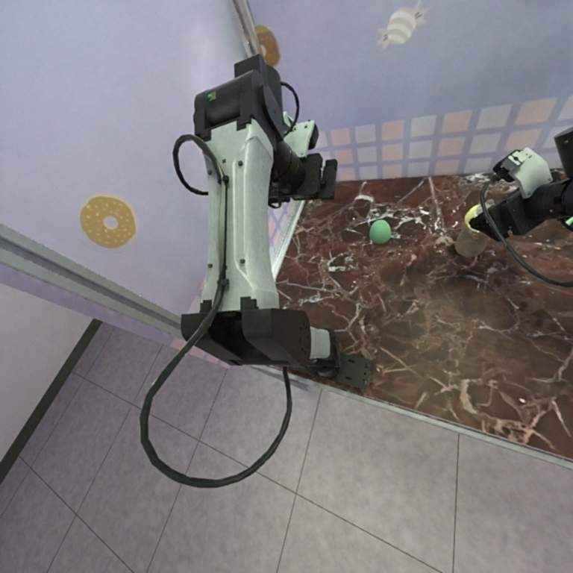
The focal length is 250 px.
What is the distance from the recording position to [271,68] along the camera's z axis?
31.9cm

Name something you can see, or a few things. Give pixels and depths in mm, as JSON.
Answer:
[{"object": "green round dome cap", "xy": [376, 232], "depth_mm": 703}]

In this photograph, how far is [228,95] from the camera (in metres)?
0.238

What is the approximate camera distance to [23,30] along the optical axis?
30.8cm

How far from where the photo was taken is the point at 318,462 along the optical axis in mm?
1151

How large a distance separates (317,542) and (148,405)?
1312mm

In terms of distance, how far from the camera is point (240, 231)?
219 mm

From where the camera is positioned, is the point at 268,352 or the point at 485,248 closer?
the point at 268,352

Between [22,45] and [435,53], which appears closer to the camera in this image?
[22,45]

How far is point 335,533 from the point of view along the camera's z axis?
3.341ft

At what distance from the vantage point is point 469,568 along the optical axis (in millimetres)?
860

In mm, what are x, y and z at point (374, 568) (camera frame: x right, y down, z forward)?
(335, 1078, 935)

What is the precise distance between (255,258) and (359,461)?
4.102 feet

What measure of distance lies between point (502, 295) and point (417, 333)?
20.6cm

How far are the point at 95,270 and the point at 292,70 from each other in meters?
0.692

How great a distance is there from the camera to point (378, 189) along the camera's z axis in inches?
32.61

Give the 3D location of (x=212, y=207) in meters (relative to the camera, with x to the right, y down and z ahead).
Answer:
(-0.070, -0.075, 0.233)

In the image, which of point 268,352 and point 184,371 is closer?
point 268,352
